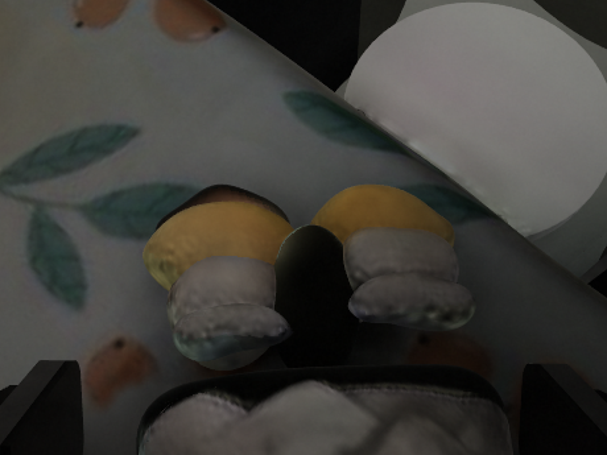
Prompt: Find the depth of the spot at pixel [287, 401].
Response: I'd say 13.9 cm.

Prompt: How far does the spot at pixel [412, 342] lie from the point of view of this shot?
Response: 20.6 cm or so.

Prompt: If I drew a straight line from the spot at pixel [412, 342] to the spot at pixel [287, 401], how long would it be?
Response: I'd say 7.4 cm.

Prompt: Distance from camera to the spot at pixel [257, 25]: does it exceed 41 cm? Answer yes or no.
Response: yes

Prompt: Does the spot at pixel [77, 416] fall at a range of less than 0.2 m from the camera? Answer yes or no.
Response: yes

